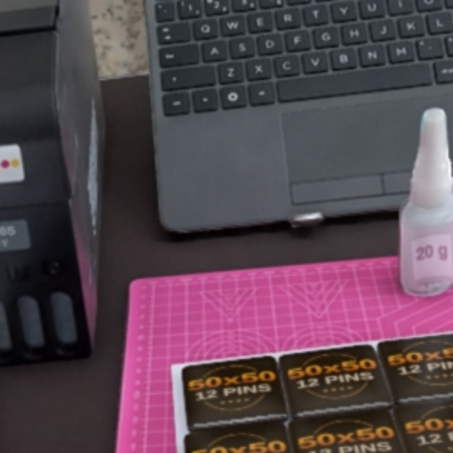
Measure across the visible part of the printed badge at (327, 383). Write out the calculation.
Actual span ≈ 5.1 cm
Edges: (283, 389), (385, 376)
Apparent span = √((385 − 283)² + (389 − 376)²) = 103 px
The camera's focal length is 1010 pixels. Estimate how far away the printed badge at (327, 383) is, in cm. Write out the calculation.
Depth = focal length × actual span / apparent span = 1010 × 5.1 / 103 = 50.0 cm
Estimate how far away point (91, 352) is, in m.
0.563
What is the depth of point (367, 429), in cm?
47.5
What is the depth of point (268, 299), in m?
0.582
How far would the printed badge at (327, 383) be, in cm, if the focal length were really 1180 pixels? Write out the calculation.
Depth = focal length × actual span / apparent span = 1180 × 5.1 / 103 = 58.4 cm
